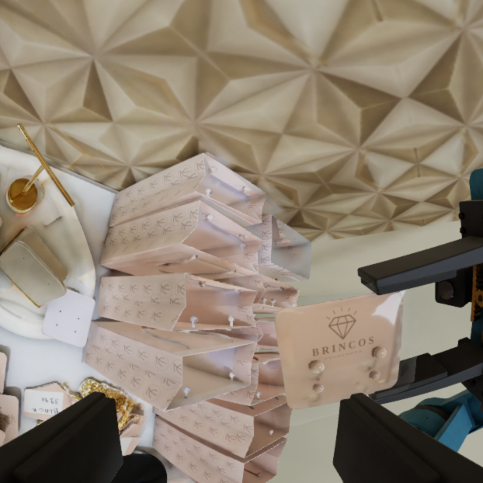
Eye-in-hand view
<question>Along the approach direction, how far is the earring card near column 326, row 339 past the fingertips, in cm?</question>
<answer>3.8</answer>
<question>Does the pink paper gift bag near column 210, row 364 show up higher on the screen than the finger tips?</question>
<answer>yes</answer>
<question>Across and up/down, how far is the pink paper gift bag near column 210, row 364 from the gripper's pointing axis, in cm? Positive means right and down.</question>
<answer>(-2.2, +4.6)</answer>
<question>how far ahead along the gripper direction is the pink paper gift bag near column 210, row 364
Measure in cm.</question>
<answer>23.5</answer>
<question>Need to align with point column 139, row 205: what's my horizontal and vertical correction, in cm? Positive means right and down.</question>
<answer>(-9.7, -12.5)</answer>
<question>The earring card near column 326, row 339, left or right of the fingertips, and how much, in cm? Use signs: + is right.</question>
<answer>+3.9</answer>
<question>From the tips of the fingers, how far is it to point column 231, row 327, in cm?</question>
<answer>18.9</answer>
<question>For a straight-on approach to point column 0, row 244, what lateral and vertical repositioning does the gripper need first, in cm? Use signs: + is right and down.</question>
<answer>(-22.1, -7.2)</answer>
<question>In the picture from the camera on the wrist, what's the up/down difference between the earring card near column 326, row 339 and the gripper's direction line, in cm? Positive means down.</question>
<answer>-2.0</answer>
